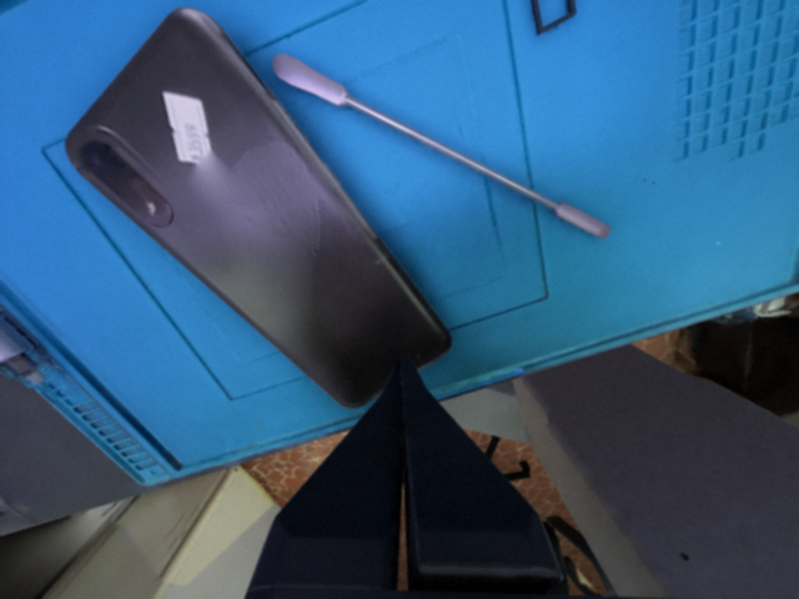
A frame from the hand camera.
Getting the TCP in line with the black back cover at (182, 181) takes 3.3 inches left and 3.0 inches up.
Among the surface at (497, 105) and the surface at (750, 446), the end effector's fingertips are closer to the surface at (497, 105).
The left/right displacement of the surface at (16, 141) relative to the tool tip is 6.2 inches left.
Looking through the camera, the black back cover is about 3.6 inches away.
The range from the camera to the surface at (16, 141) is 3.9 inches.
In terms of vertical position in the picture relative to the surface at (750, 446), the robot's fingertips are further up.
